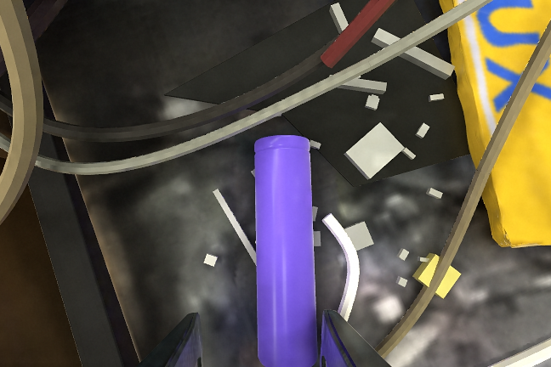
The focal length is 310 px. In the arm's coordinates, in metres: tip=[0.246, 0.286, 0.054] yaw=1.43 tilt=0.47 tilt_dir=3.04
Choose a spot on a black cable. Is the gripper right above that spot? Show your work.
Black cable: pixel (185, 121)
Spot straight below the gripper: (259, 326)
Error right in the picture ≈ -0.018 m
Error up in the picture ≈ 0.060 m
Picture right, in the arm's axes = (cos(yaw), sin(yaw)) = (cos(1.43), sin(1.43)) = (0.140, 0.990)
Picture up, in the arm's axes = (-sin(yaw), cos(yaw)) = (-0.990, 0.140)
Move = error right × picture right + error up × picture up = -0.018 × (0.140, 0.990) + 0.060 × (-0.990, 0.140) = (-0.062, -0.009) m
New position = tip + move = (0.246, 0.286) + (-0.062, -0.009) = (0.184, 0.277) m
Distance to move = √((-0.062)² + (-0.009)²) = 0.063 m
Lined up (within 0.02 m)? 0.063 ≥ 0.02, so no
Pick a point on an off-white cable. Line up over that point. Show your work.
Off-white cable: pixel (207, 140)
Spot straight below the gripper: (259, 326)
Error right in the picture ≈ -0.012 m
Error up in the picture ≈ 0.055 m
Picture right, in the arm's axes = (cos(yaw), sin(yaw)) = (cos(1.43), sin(1.43)) = (0.140, 0.990)
Picture up, in the arm's axes = (-sin(yaw), cos(yaw)) = (-0.990, 0.140)
Move = error right × picture right + error up × picture up = -0.012 × (0.140, 0.990) + 0.055 × (-0.990, 0.140) = (-0.056, -0.004) m
New position = tip + move = (0.246, 0.286) + (-0.056, -0.004) = (0.190, 0.282) m
Distance to move = √((-0.056)² + (-0.004)²) = 0.056 m
Lined up before moving (within 0.02 m)? 0.056 ≥ 0.02, so no
